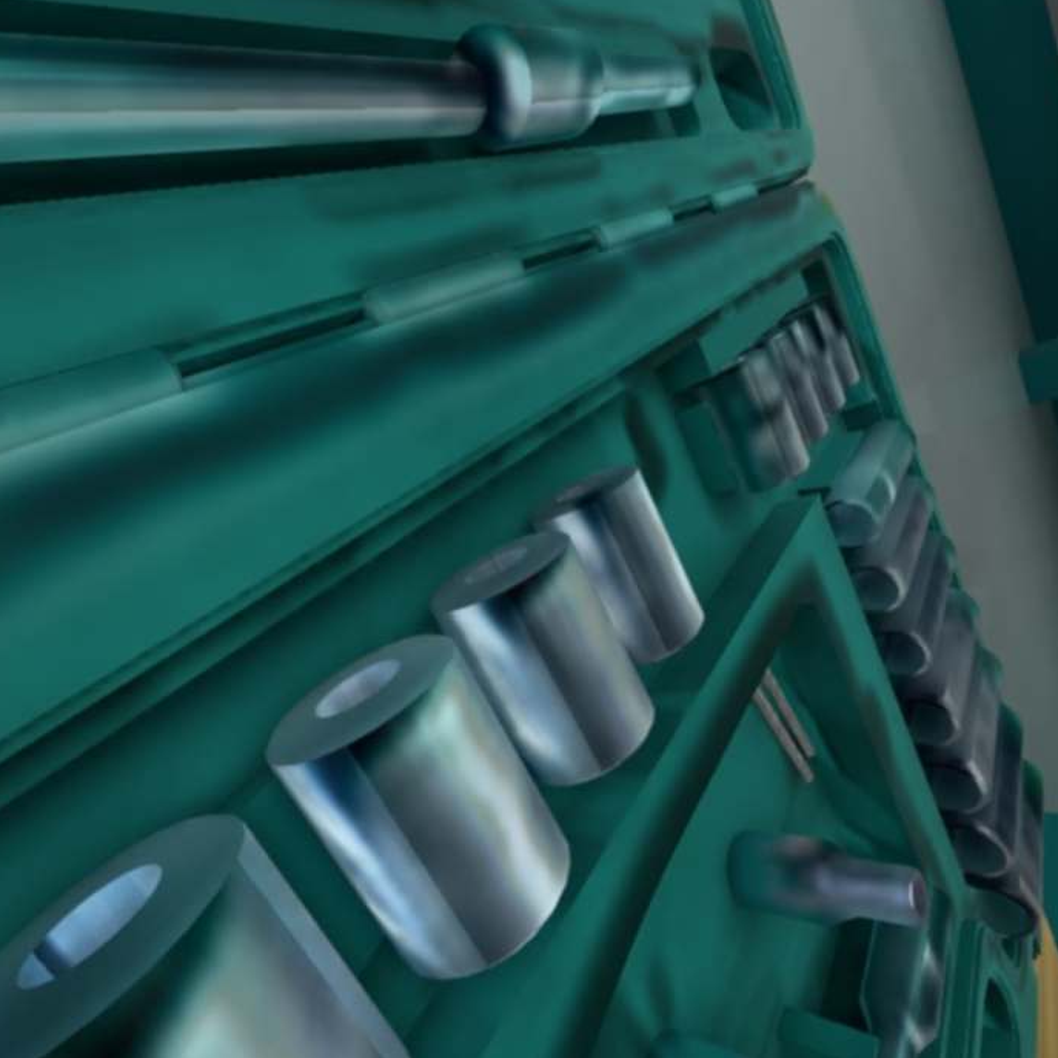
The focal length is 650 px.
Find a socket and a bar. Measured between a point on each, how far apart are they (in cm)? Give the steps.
Socket: pixel (425, 849), depth ≈ 4.3 cm
Bar: pixel (555, 94), depth ≈ 7.0 cm
Offset in the image plane ≈ 7.1 cm
Depth offset = 7.0 - 4.3 = 2.7 cm
Straight-line distance = sqrt(offset in the image plane^2 + depth offset^2) = sqrt(7.1^2 + 2.7^2) = 7.6 cm
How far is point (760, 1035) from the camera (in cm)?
10.0
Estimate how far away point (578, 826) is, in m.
0.069
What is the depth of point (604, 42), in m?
0.092
